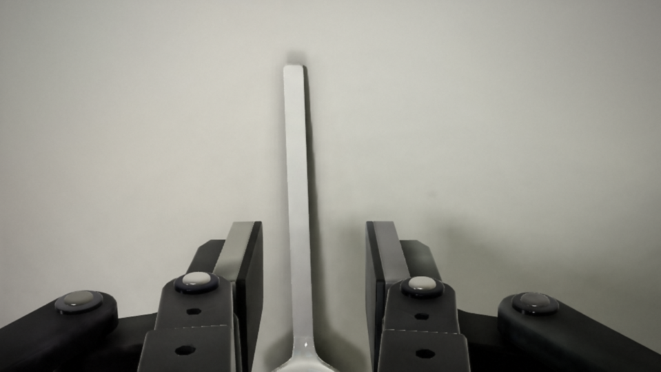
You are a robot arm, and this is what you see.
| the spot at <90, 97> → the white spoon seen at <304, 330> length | 10.0 centimetres. |
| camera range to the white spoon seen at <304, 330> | 25.5 centimetres. |
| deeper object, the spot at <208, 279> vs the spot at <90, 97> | The spot at <90, 97>. |
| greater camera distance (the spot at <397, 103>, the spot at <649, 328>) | The spot at <649, 328>. |
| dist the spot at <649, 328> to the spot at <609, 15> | 11.7 centimetres. |
